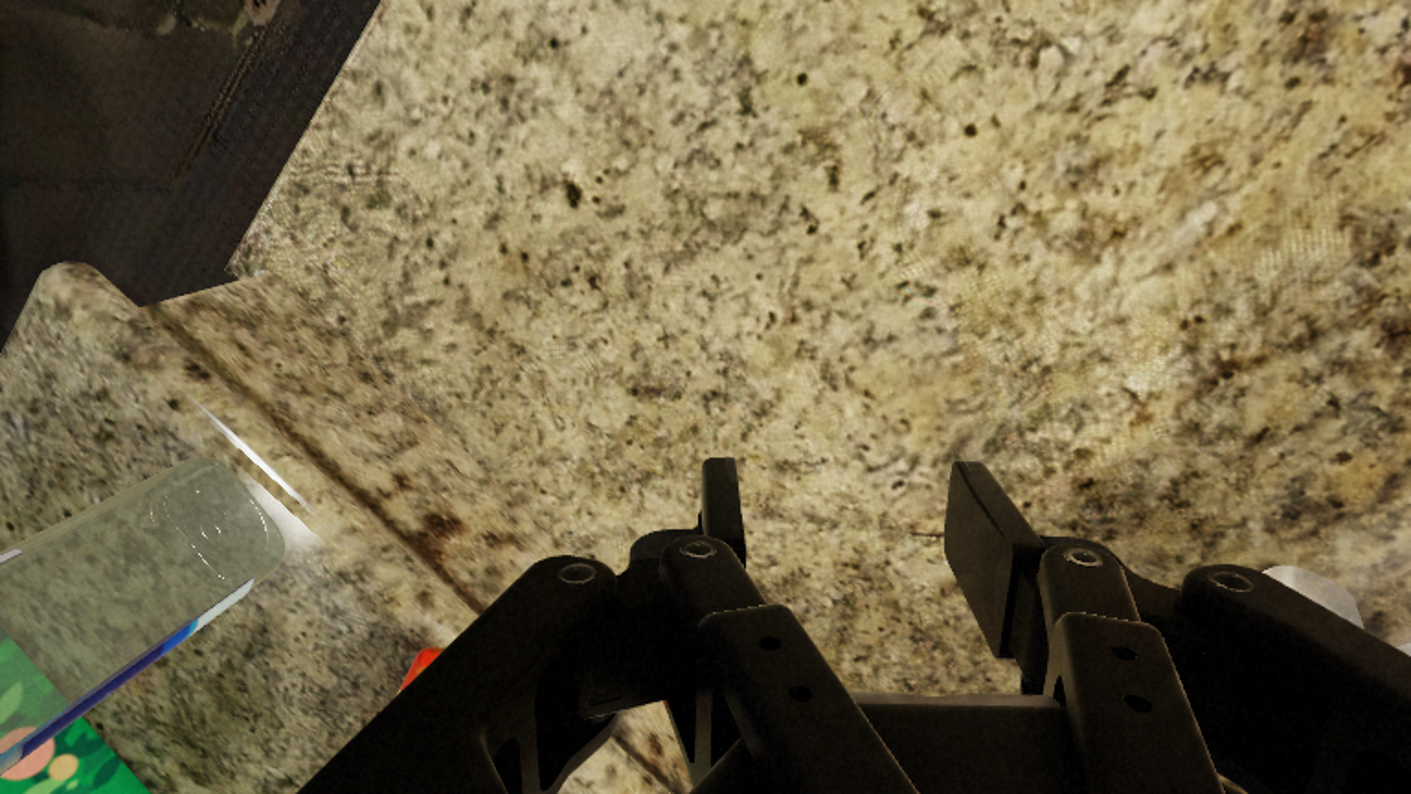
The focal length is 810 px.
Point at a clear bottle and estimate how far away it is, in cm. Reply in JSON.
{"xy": [112, 578], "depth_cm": 28.7}
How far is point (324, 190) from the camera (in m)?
0.425
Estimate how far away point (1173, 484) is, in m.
0.370
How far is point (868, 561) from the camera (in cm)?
42.1
